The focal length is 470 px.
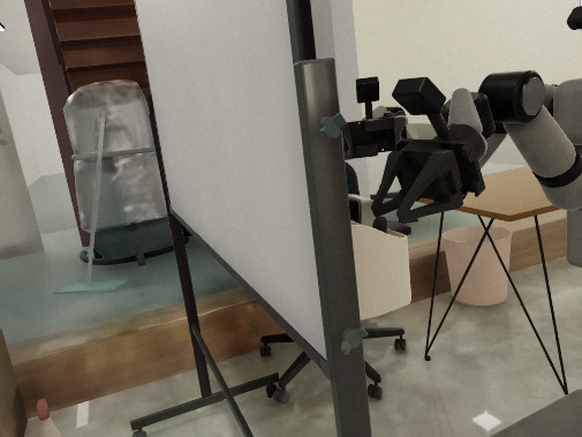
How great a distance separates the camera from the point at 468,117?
1.836 feet

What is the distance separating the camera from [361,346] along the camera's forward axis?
483 mm

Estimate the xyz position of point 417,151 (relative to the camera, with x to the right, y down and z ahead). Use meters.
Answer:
(0.142, -0.075, 0.536)

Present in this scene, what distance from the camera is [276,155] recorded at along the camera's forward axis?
0.549 metres

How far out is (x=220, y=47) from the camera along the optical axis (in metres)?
0.674

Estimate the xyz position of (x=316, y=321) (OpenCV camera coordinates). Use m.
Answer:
(0.028, 0.115, 0.533)

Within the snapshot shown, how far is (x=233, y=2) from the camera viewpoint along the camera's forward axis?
585mm

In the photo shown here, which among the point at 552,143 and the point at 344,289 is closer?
the point at 344,289

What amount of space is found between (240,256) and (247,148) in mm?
230

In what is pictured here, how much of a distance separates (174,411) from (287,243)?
141.7 centimetres

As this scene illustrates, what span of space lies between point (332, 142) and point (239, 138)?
271 millimetres

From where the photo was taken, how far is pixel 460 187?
523 millimetres

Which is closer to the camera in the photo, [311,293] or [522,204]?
[311,293]

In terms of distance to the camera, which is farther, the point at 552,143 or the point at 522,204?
the point at 522,204

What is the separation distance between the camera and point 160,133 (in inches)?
58.27

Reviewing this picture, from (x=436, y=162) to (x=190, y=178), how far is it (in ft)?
2.396

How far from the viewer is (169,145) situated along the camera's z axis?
1339 mm
